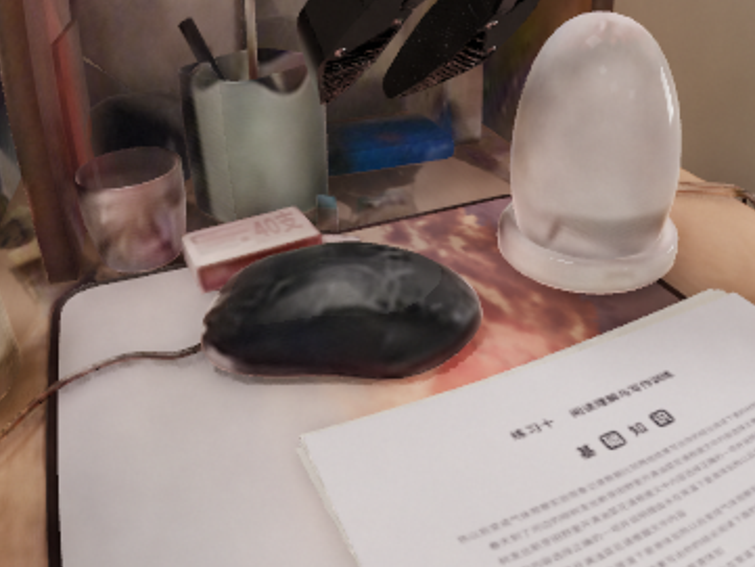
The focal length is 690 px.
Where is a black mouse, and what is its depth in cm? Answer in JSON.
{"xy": [329, 304], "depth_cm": 26.8}
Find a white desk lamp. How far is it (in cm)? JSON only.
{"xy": [592, 176], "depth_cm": 30.9}
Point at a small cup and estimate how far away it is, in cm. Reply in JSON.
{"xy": [118, 214], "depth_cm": 32.8}
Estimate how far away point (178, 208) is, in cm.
35.5
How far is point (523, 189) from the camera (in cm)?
33.6
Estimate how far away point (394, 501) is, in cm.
20.2
